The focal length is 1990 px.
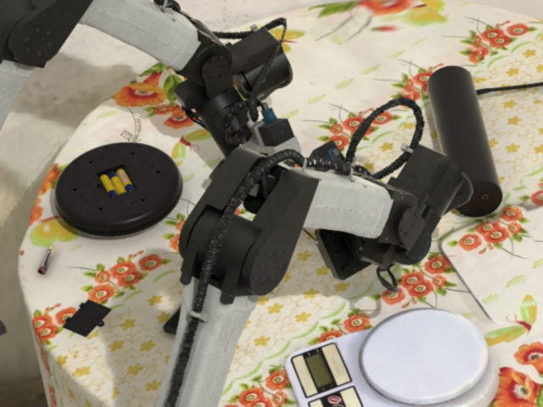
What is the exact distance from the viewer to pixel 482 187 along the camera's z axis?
7.814 ft

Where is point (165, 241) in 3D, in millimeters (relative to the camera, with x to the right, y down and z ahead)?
(-130, 46, 2440)

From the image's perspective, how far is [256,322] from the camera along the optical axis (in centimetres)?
231.9

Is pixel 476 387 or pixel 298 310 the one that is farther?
pixel 298 310

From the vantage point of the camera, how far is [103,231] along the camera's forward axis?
2430 mm

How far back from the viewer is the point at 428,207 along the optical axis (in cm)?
217.1

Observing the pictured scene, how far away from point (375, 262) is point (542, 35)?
25.00 inches

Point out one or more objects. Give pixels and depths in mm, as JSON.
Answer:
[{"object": "dark silver battery", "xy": [47, 255], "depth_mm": 2427}, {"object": "black battery cover", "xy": [80, 326], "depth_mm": 2343}]

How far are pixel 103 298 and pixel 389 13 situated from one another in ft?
2.08

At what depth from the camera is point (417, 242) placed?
2.17 metres

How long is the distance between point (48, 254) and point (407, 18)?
629 mm

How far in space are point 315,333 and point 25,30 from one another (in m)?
0.48

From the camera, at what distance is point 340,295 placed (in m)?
2.34

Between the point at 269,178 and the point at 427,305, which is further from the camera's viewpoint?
the point at 427,305

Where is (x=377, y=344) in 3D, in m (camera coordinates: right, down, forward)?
(0.118, 0.158, 2.225)

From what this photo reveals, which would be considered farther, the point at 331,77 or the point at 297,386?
the point at 331,77

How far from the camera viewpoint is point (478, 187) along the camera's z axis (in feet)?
7.81

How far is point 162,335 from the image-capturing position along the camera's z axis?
2.32 metres
